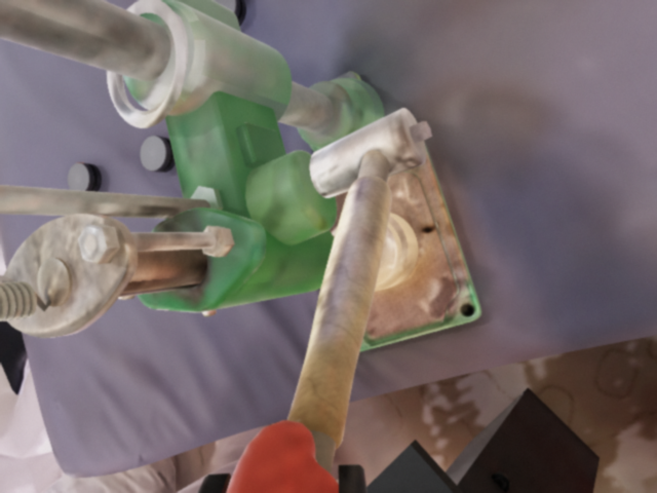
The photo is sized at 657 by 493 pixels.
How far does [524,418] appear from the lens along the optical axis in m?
0.776

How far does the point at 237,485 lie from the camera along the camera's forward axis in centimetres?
13.6

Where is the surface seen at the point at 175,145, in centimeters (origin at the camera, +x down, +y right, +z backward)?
(-5.2, -7.9, -30.1)

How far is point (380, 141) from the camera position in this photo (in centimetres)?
26.3

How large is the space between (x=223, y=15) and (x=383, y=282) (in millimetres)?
204

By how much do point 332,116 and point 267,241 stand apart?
177mm

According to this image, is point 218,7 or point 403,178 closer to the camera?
point 218,7

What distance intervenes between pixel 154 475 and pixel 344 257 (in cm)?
112.4

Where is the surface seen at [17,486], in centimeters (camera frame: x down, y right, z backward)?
(31.1, -40.3, -76.2)

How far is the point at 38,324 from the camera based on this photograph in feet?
0.686

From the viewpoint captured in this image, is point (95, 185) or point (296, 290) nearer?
point (296, 290)

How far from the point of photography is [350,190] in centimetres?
24.0

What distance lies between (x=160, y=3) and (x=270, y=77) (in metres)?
0.070

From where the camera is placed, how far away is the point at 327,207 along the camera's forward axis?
292mm

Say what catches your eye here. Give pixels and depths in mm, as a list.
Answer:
- green apparatus (199, 70): 275 mm

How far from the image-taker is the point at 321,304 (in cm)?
18.8

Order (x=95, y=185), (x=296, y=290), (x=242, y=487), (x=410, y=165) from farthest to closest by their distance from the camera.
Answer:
(x=95, y=185), (x=296, y=290), (x=410, y=165), (x=242, y=487)

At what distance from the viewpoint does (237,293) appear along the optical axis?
26.3 centimetres
